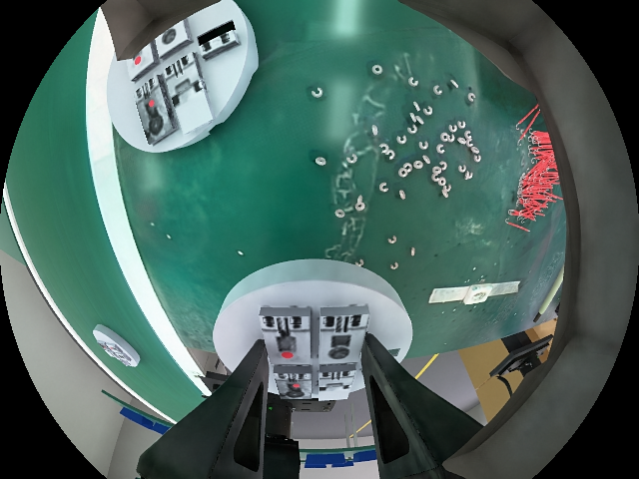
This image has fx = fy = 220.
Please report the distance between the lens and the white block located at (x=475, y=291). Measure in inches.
approx. 6.8 in
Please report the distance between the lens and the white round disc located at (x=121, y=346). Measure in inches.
approx. 9.0 in
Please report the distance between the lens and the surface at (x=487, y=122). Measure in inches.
approx. 4.1 in
